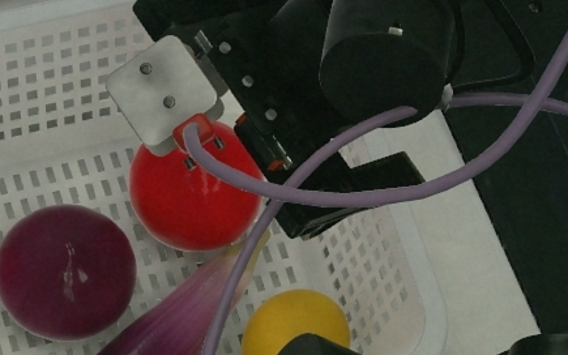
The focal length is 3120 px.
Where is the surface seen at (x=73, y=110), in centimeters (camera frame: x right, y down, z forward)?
(-12.0, -3.8, 178.0)

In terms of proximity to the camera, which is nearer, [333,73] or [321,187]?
[333,73]

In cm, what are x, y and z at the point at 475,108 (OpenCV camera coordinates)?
(11.3, -4.0, 183.7)

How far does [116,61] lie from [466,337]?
0.263 m

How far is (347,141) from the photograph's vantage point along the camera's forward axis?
4.594 feet

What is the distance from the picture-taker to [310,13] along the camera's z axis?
1.477 m

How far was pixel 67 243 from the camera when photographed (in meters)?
1.699

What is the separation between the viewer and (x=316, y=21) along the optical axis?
1475 millimetres

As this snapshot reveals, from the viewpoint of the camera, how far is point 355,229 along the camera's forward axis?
1.730 meters

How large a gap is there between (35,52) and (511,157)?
291mm

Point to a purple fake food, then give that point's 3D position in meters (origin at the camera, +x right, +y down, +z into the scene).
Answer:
(76, 246), at (-0.113, 0.037, 1.699)

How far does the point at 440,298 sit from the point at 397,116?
275mm

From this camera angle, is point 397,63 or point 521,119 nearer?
point 521,119

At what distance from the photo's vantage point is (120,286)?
5.621 feet

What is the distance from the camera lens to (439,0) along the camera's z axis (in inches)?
55.92

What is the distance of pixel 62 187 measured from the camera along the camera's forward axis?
1789 mm

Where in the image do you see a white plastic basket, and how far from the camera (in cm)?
[65,15], 172.2 cm

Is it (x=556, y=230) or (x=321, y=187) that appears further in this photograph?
(x=556, y=230)

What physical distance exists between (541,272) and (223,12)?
334 mm
